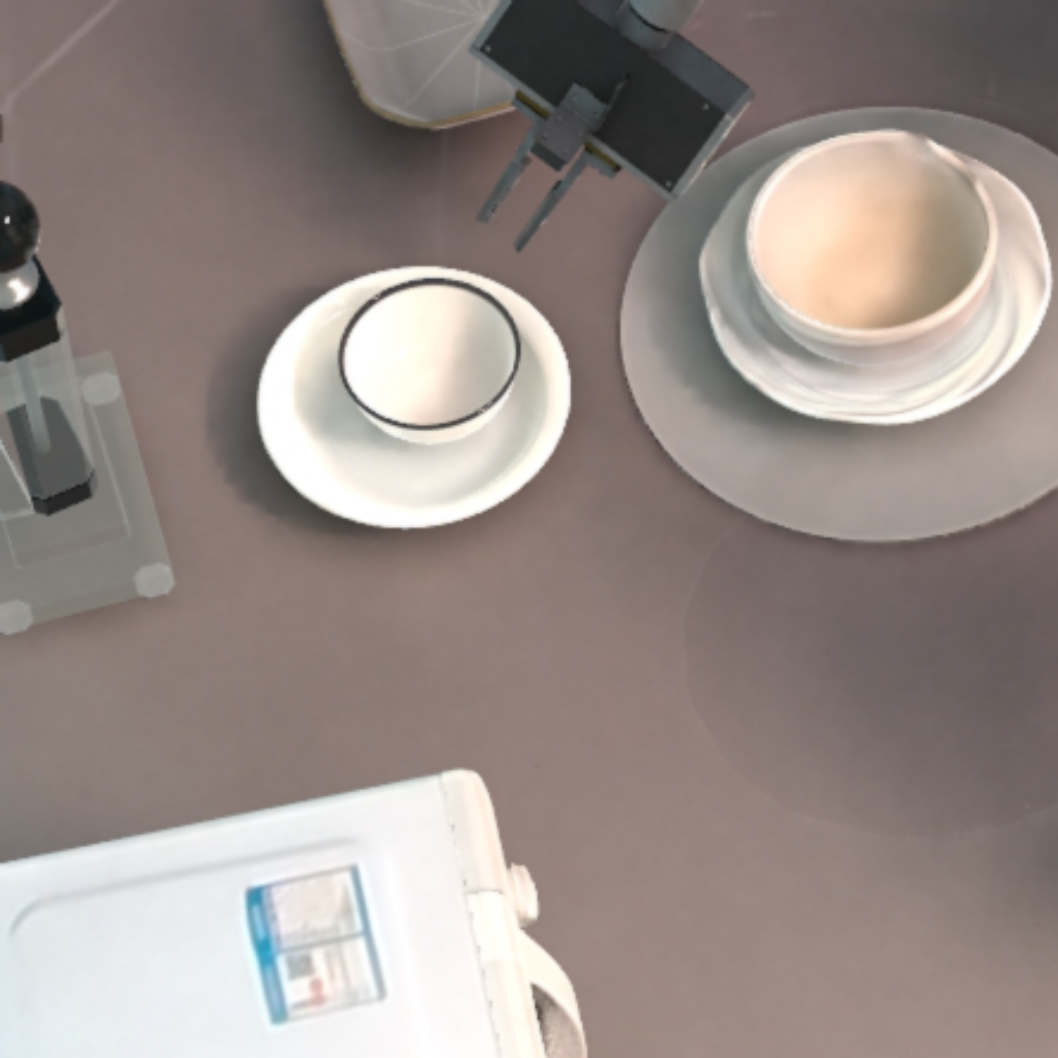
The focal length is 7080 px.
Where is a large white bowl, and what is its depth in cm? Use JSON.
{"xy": [871, 246], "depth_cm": 455.1}
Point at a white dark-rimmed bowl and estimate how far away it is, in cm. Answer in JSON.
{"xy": [462, 350], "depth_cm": 452.2}
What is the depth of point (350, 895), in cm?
402.2
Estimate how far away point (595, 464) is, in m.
4.500
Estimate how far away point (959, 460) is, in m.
4.488
